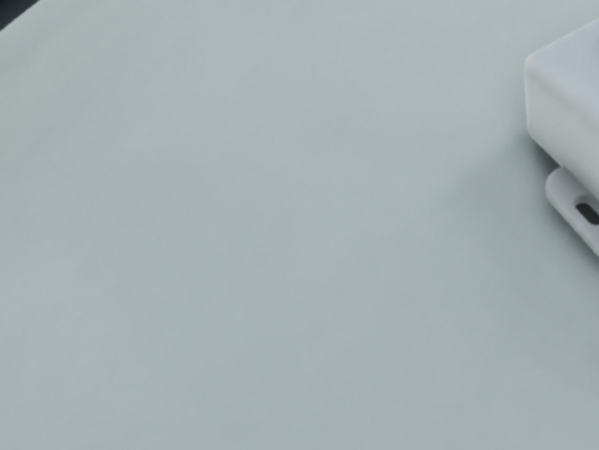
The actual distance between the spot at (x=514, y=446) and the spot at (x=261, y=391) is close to 6.6 cm.
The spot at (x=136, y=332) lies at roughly 16.2 cm from the camera.
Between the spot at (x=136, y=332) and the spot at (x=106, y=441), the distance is 3.7 cm.
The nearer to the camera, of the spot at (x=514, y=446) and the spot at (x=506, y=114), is the spot at (x=514, y=446).
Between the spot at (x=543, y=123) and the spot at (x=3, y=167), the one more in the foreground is the spot at (x=543, y=123).
